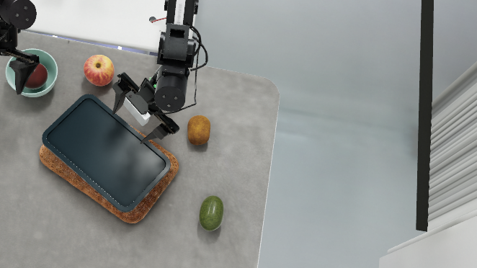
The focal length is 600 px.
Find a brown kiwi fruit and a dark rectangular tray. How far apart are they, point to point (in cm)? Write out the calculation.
Brown kiwi fruit: pixel (203, 128), depth: about 144.5 cm
Dark rectangular tray: pixel (104, 154), depth: about 137.4 cm
Offset in the image plane: about 23.5 cm
Depth offset = 144.5 - 137.4 = 7.1 cm
Total distance = sqrt(offset in the image plane^2 + depth offset^2) = sqrt(23.5^2 + 7.1^2) = 24.5 cm
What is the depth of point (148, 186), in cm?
135.5
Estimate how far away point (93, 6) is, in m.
1.57
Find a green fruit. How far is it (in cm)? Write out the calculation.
Position in the image: (211, 214)
Opposite edges: (211, 195), (211, 231)
Size in the image = 231 - 195 = 36 px
True size: about 8.3 cm
Depth = focal length * true size / size in the image = 600 * 8.3 / 36 = 138.3 cm
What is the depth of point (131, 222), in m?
1.39
